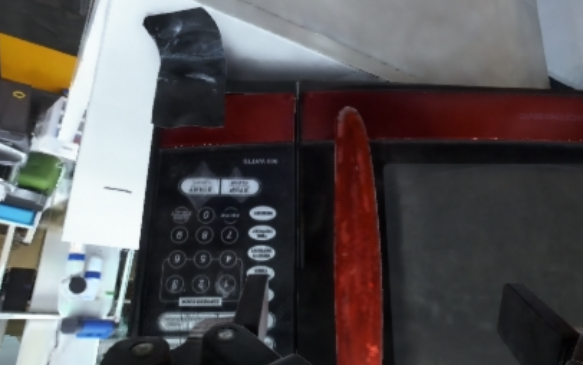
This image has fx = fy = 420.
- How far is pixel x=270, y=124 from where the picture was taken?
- Around 0.298 metres.
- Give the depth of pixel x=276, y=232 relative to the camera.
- Maybe 0.277 metres.
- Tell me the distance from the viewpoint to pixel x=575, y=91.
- About 0.303 metres from the camera.
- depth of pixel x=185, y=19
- It's roughly 0.290 metres from the lens.
